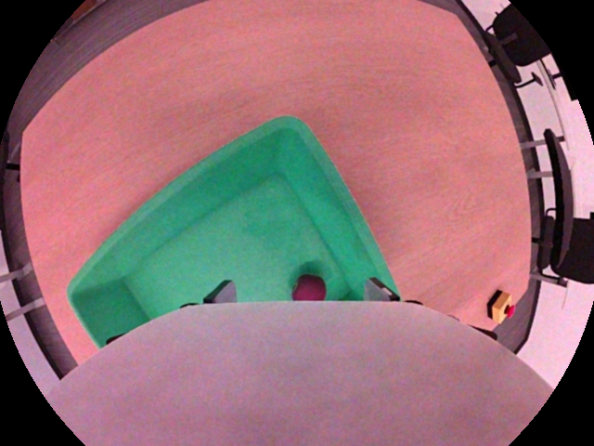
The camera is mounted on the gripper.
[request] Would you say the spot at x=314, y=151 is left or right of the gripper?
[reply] Right
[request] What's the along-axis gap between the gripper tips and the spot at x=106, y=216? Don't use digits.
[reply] One hundred thirty millimetres
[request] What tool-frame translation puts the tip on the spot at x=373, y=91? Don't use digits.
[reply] Right one hundred thirty-eight millimetres, up two hundred ninety-six millimetres, forward one hundred ninety-four millimetres
